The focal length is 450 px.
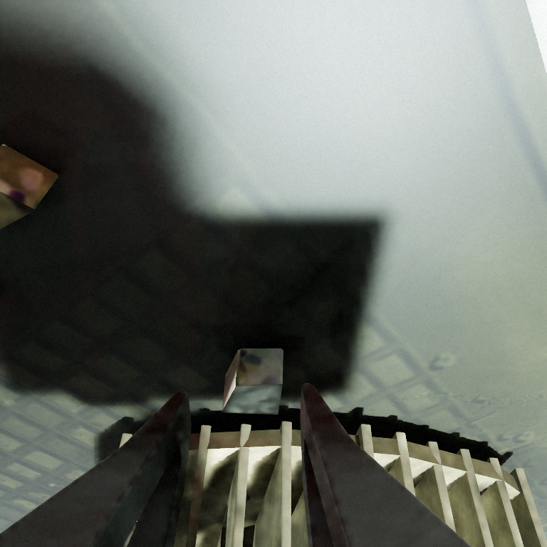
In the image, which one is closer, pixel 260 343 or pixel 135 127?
pixel 135 127

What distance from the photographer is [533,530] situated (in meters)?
0.160

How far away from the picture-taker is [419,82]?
8.9cm

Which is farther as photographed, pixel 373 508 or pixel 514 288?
pixel 514 288

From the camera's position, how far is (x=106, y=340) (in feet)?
0.450

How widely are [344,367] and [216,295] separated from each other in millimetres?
50

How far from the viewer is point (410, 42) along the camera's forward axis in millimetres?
84

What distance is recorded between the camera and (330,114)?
9.3cm

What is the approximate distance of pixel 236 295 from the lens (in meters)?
0.125

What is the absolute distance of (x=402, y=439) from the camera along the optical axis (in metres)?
0.155

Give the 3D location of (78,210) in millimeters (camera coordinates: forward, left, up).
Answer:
(107, 47, 15)

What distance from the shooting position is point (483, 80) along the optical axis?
88 millimetres

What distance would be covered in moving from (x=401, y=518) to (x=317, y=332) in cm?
7.1

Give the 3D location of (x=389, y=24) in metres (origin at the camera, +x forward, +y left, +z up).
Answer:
(0.082, -0.021, 0.046)

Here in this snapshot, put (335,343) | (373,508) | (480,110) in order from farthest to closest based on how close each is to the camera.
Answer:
(335,343)
(480,110)
(373,508)

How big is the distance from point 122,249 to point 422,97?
7.9 centimetres

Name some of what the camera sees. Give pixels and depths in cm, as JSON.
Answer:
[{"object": "block", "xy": [262, 392], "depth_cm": 13.1}]

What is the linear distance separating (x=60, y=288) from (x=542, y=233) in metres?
0.127
